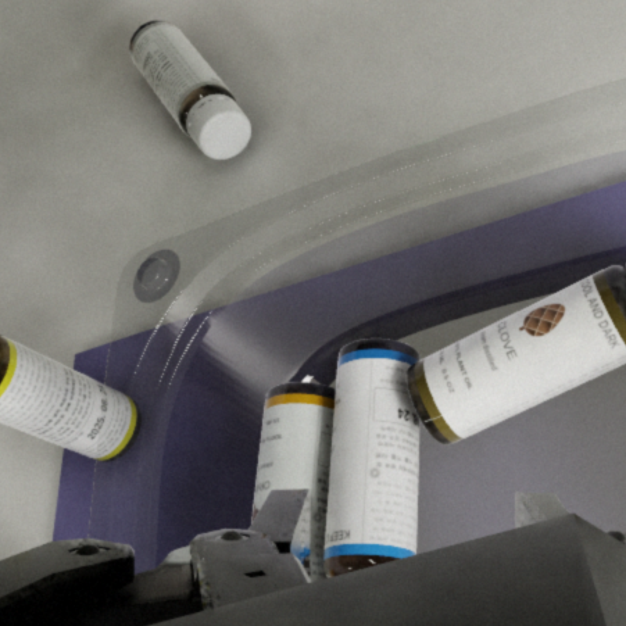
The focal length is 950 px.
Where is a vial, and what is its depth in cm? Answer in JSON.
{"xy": [537, 337], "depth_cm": 23.5}
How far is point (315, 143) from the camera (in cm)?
34.6
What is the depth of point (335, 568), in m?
0.24
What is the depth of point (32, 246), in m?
0.40
